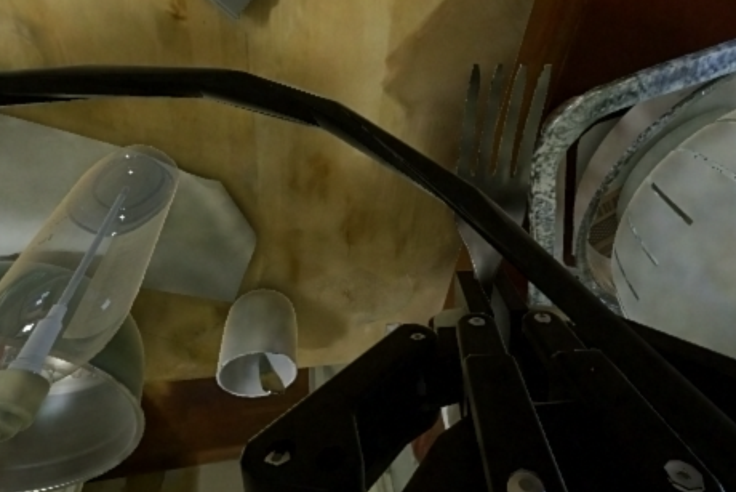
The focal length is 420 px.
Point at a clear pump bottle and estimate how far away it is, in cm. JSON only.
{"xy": [112, 257], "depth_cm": 27.2}
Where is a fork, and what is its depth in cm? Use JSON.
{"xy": [496, 185], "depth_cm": 14.9}
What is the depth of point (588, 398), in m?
0.086
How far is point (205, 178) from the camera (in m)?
0.414
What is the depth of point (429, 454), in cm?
8.5
